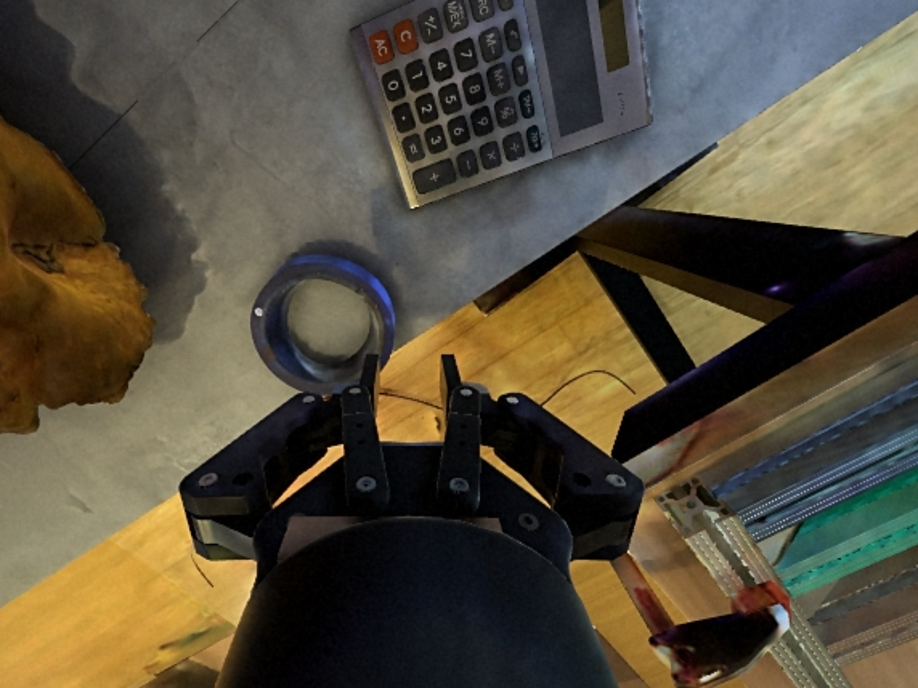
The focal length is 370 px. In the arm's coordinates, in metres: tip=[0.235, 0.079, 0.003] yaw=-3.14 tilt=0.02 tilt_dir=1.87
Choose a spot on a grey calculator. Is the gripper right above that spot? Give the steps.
Grey calculator: pixel (530, 74)
Where the gripper would land: (408, 321)
Error right in the image ≈ 0.066 m
Error up in the image ≈ 0.152 m
Image right, in the arm's axes = (cos(yaw), sin(yaw)) = (cos(-3.14), sin(-3.14)) = (-1.000, -0.002)
Image up, in the arm's axes = (-sin(yaw), cos(yaw)) = (0.002, -1.000)
Move = error right · image right + error up · image up = 0.066 · (-1.000, -0.002) + 0.152 · (0.002, -1.000) = (-0.066, -0.152) m
Target = tip + move = (0.235, 0.079) + (-0.066, -0.152) = (0.169, -0.073) m
Distance to move = √((-0.066)² + (-0.152)²) = 0.166 m
Lined up (within 0.02 m)? 0.166 ≥ 0.02, so no
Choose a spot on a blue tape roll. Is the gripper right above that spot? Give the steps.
Blue tape roll: pixel (270, 307)
Where the gripper would land: (408, 321)
Error right in the image ≈ -0.090 m
Error up in the image ≈ 0.019 m
Image right, in the arm's axes = (cos(yaw), sin(yaw)) = (cos(-3.14), sin(-3.14)) = (-1.000, -0.002)
Image up, in the arm's axes = (-sin(yaw), cos(yaw)) = (0.002, -1.000)
Move = error right · image right + error up · image up = -0.090 · (-1.000, -0.002) + 0.019 · (0.002, -1.000) = (0.090, -0.019) m
Target = tip + move = (0.235, 0.079) + (0.090, -0.019) = (0.325, 0.060) m
Distance to move = √(0.090² + (-0.019)²) = 0.092 m
Lined up (within 0.02 m)? 0.092 ≥ 0.02, so no
